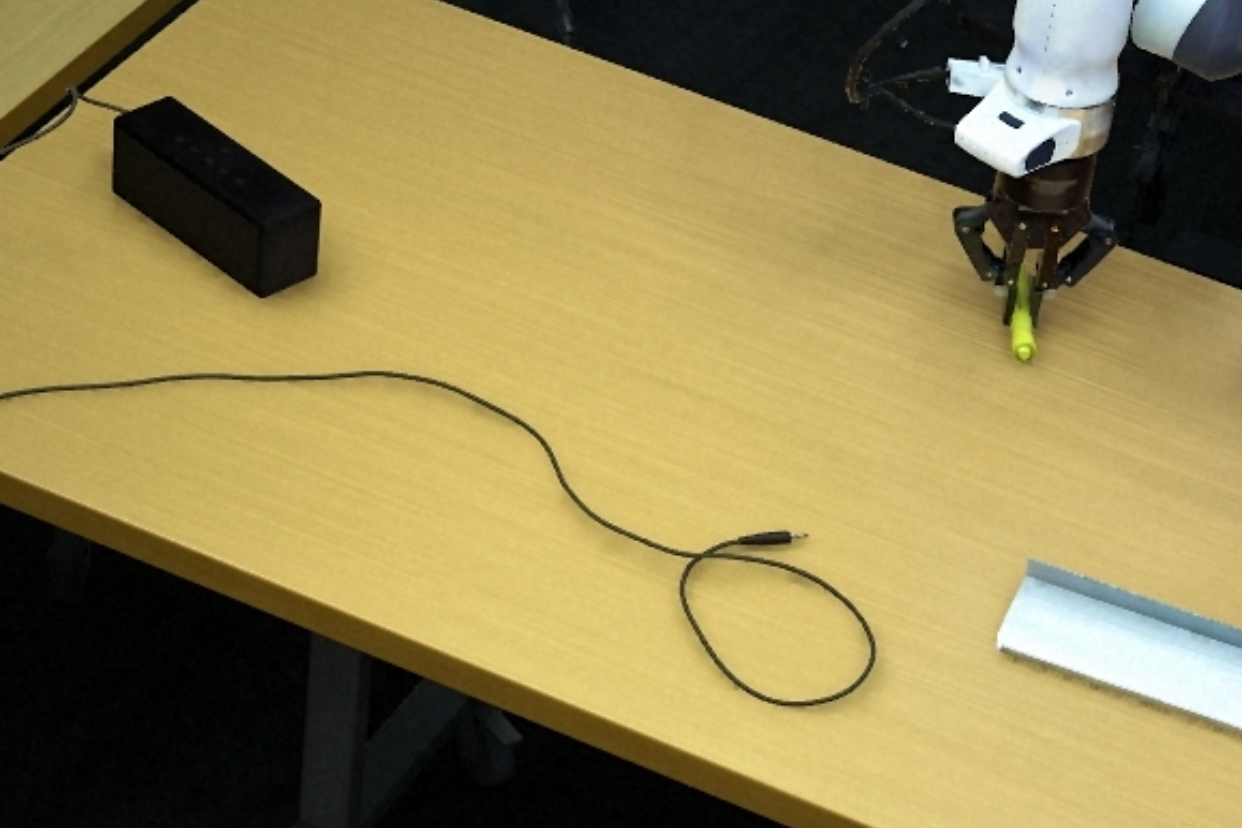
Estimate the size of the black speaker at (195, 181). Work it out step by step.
True size ≈ 20.1 cm
Opposite edges: (113, 122), (317, 269)
Size in the image = √((317 − 113)² + (269 − 122)²) = 251 px
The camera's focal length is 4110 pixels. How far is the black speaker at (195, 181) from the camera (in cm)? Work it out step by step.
Depth = focal length × true size / size in the image = 4110 × 20.1 / 251 = 329.1 cm
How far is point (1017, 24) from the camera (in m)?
3.12
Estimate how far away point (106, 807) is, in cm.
379.7
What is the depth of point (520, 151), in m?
3.41
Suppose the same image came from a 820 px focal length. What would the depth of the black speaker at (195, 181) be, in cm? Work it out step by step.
Depth = focal length × true size / size in the image = 820 × 20.1 / 251 = 65.7 cm
